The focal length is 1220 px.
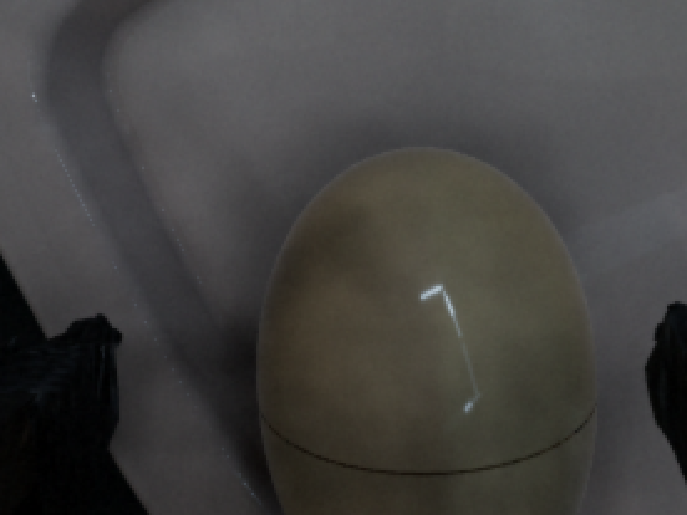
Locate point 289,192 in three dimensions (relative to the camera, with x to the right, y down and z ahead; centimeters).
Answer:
(-0.8, -0.9, 17.2)

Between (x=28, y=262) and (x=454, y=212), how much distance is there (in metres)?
0.062

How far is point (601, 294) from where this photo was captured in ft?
0.578

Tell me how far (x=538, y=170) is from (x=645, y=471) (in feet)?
0.161

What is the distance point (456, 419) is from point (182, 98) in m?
0.062

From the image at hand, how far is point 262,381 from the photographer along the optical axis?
5.93 inches

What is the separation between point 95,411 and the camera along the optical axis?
0.139 m

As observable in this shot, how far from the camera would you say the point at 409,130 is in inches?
6.66

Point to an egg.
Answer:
(434, 314)

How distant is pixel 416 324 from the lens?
13.5 centimetres

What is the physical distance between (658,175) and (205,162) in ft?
0.207

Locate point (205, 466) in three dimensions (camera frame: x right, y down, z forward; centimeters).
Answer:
(-1.9, 2.9, 17.5)

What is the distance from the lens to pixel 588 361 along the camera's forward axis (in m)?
0.147

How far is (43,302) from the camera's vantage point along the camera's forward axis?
16.8 cm

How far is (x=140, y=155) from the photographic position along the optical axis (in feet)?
0.561
